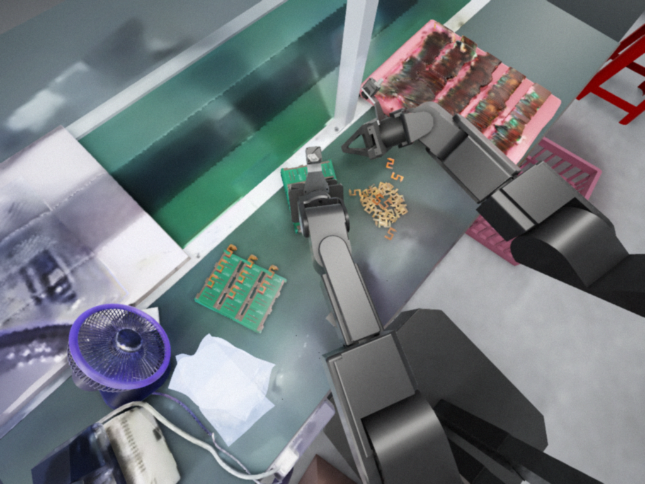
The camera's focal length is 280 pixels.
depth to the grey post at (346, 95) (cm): 61.4
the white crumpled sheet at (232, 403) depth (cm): 51.1
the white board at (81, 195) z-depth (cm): 60.1
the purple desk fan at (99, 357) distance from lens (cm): 38.1
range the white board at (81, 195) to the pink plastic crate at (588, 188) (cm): 181.5
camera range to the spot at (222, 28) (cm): 78.9
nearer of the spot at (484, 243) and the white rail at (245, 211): white rail at (245, 211)
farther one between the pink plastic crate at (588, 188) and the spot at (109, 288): pink plastic crate at (588, 188)
